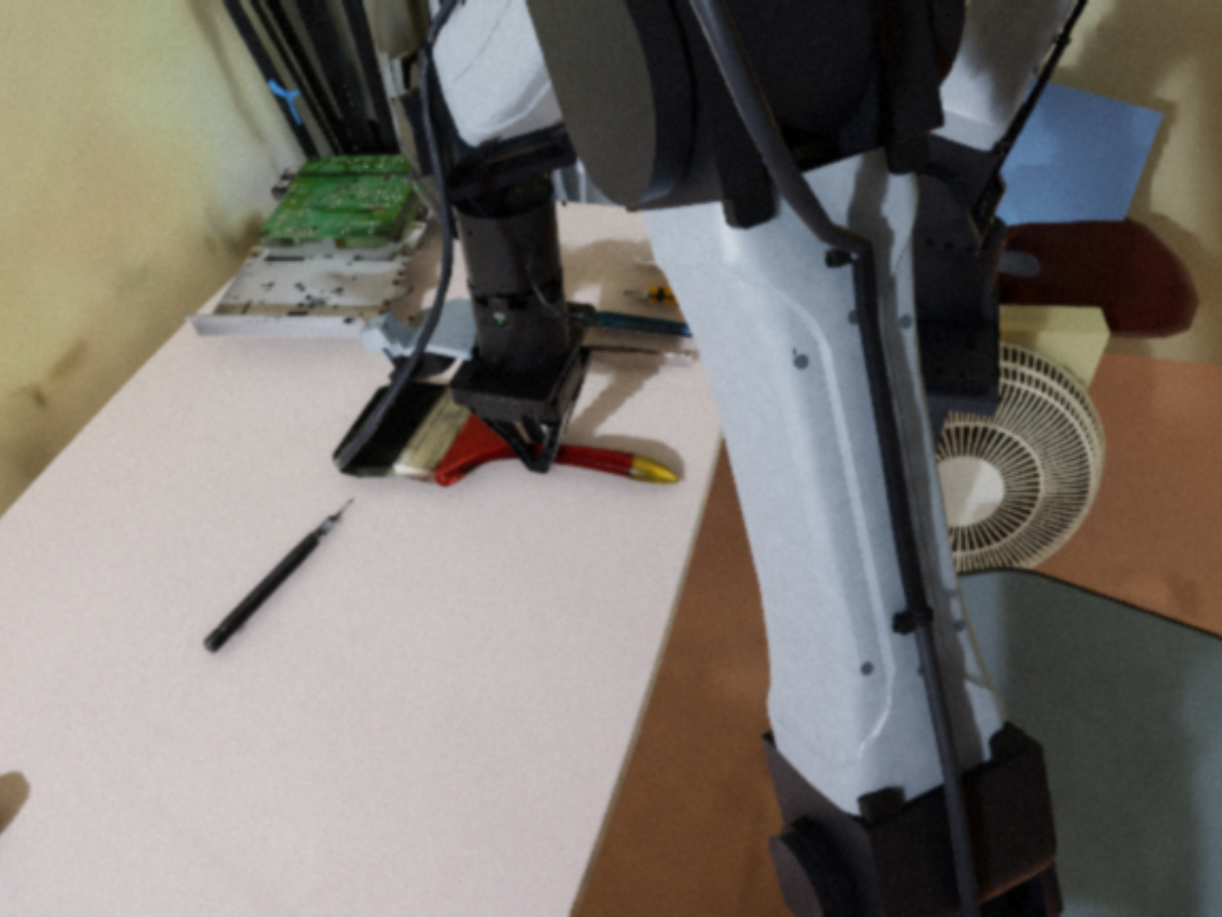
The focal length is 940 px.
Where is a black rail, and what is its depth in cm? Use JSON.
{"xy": [295, 126], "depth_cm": 93.4}
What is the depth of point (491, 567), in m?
0.596
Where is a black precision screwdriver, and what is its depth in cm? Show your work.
Pixel: (223, 631)
Edge pixels: (207, 649), (352, 498)
Apparent size = sqrt((352 - 207)^2 + (649 - 498)^2) = 209 px
Real size: about 14.0 cm
Distance from the camera = focal length * real size / apparent size = 940 * 14.0 / 209 = 63.0 cm
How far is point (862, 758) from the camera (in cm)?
28.5
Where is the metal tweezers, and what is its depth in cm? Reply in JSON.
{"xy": [629, 359], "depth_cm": 72.1}
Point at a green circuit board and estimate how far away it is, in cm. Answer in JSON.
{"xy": [359, 215], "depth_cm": 83.6}
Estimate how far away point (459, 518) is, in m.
0.629
